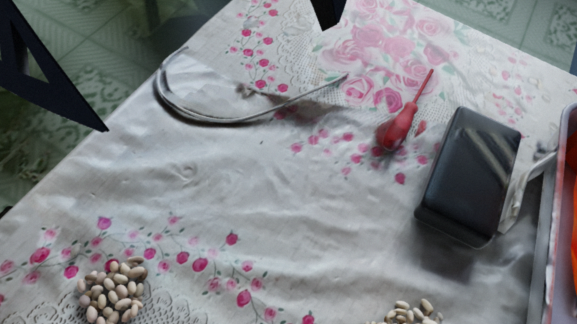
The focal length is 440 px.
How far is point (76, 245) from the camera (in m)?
0.347
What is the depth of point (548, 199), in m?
0.410
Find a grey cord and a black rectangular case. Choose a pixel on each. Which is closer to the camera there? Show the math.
Grey cord: at (162, 65), depth ≈ 45.8 cm
Black rectangular case: at (465, 178), depth ≈ 40.3 cm
Depths: 40.3 < 45.8
Closer to the camera: black rectangular case
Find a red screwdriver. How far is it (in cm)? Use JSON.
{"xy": [392, 142], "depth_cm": 42.9}
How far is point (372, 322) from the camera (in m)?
0.348
